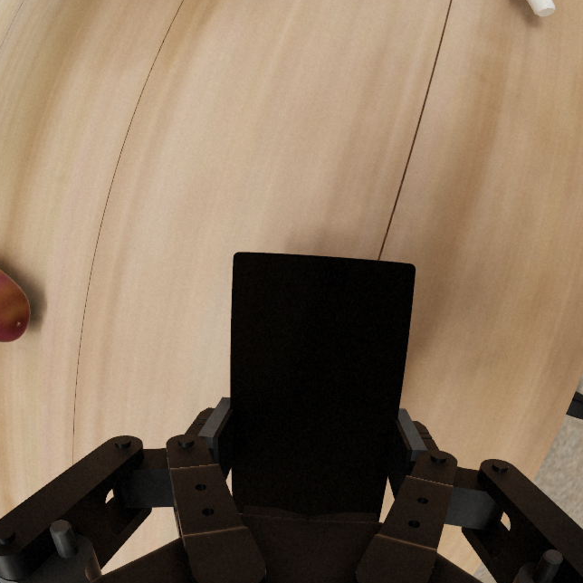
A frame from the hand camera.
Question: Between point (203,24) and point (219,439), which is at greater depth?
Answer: point (203,24)

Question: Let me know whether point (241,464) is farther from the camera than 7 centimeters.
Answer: yes

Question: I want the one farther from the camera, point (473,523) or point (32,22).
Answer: point (32,22)

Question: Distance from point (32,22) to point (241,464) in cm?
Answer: about 32.7 centimeters

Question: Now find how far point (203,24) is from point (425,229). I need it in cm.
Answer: about 17.4 centimeters

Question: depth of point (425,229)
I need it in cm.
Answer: about 18.9 centimeters

